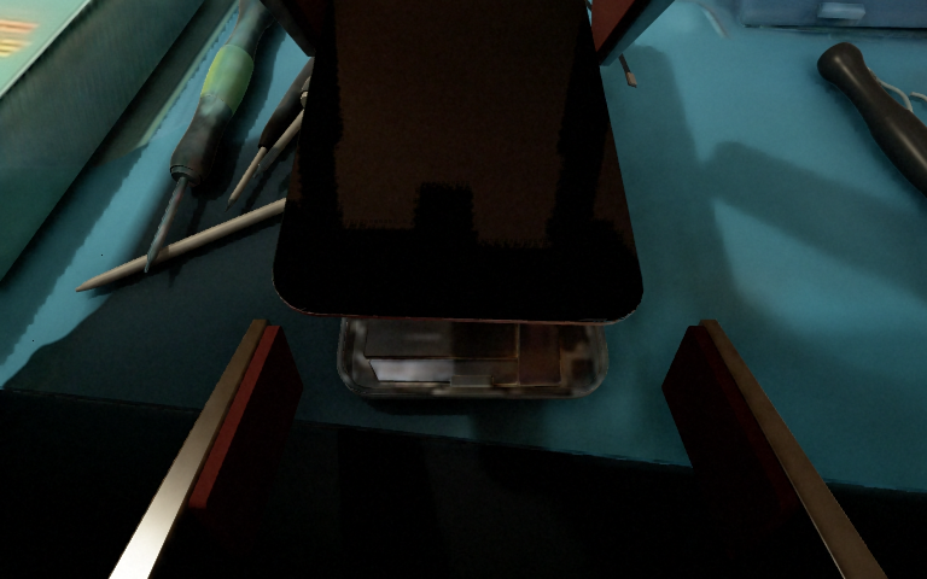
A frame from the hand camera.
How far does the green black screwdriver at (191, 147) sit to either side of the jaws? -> 10.0 centimetres left.
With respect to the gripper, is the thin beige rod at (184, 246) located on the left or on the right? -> Left.
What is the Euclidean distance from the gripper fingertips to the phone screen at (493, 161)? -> About 4.7 centimetres.
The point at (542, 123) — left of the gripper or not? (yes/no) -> No.
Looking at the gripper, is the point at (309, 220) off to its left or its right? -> Left.
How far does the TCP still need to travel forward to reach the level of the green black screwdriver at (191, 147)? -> About 8.1 centimetres.
